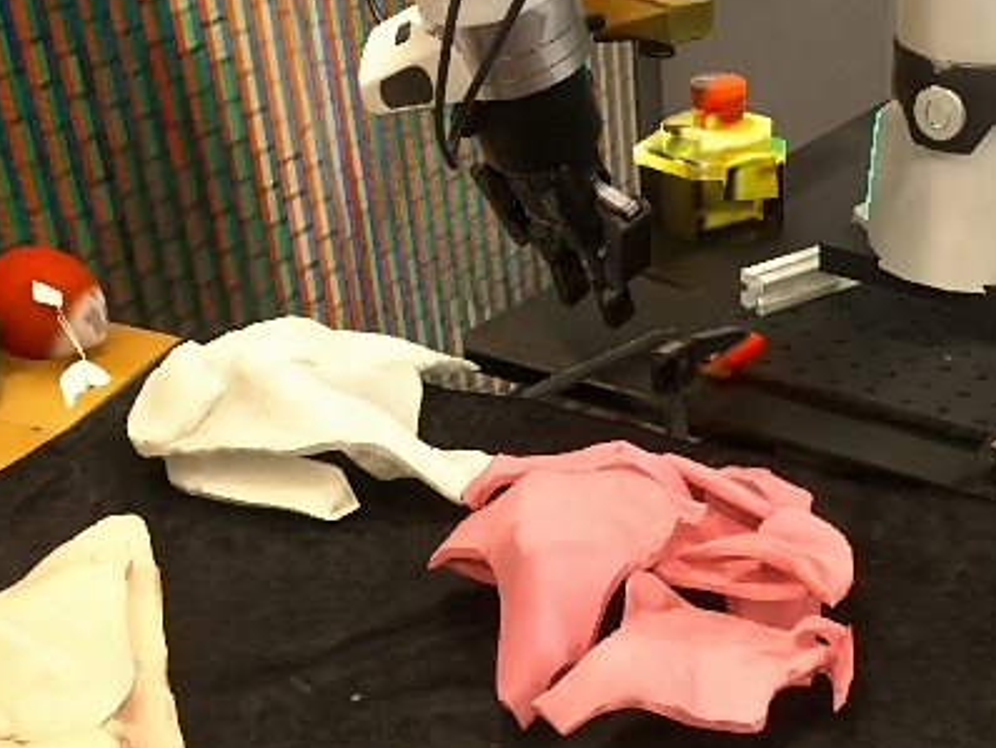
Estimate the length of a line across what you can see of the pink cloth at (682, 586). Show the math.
Actual size ≈ 15.8 cm
Edge pixels: (498, 589), (850, 584)
Size in the image = sqrt((850 - 498)^2 + (589 - 584)^2) = 352 px
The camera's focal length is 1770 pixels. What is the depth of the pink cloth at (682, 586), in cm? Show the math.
Depth = focal length * actual size / size in the image = 1770 * 15.8 / 352 = 79.4 cm
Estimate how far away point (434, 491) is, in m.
0.976
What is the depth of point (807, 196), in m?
1.416
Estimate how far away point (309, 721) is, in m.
0.802
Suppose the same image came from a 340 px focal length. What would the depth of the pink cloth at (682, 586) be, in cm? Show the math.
Depth = focal length * actual size / size in the image = 340 * 15.8 / 352 = 15.3 cm
